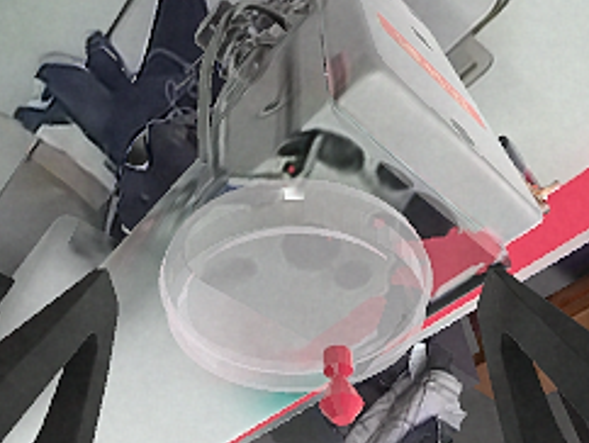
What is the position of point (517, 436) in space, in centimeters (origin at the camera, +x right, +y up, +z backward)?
(4.6, -4.5, -10.8)

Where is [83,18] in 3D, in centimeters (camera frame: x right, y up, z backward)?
(-13.6, 13.1, -33.4)

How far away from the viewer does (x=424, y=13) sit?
0.335 m

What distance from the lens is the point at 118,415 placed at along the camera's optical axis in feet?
0.715

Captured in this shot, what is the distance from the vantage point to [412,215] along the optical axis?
0.149m

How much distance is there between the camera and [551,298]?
108.0 cm

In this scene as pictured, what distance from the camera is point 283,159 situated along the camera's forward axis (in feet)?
0.474

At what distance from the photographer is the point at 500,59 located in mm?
356

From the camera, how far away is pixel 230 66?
0.180 m

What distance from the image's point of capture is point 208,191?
182mm

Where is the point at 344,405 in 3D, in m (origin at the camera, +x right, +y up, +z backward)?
(0.015, -0.055, -0.154)

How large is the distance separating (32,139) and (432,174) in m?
0.337

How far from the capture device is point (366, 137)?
0.143 m
